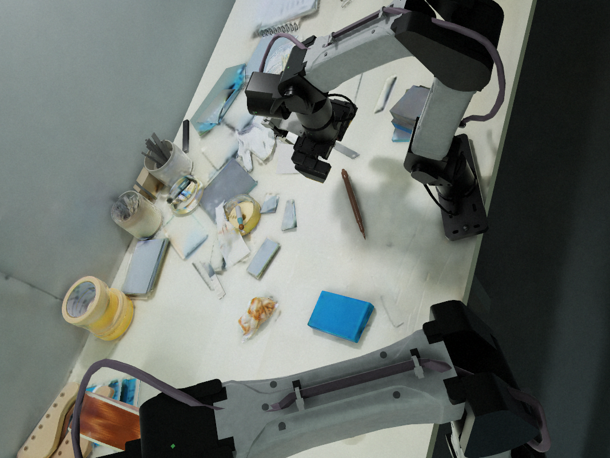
Of the blue-grey rectangular slab near (141, 253) and the blue sanding block near (341, 319), nearest the camera position is the blue sanding block.
In the depth comparison of the surface at (487, 16) and the tape roll near (255, 216), the closer one is the surface at (487, 16).
The estimated depth of the surface at (423, 360) from the camera is 44.4 centimetres.
Given the surface at (473, 24) and the ring notebook near (295, 7), the farther one from the lens is the ring notebook near (295, 7).
